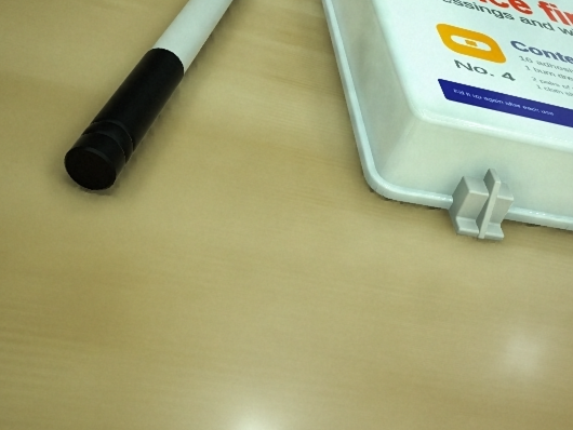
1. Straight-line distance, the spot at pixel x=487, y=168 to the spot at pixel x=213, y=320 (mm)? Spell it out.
Eighty-nine millimetres
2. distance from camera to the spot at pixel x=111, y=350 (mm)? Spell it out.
One hundred thirty-six millimetres
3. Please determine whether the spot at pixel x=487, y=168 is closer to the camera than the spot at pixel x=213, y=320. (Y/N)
N
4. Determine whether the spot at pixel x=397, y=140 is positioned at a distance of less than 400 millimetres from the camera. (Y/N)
Y
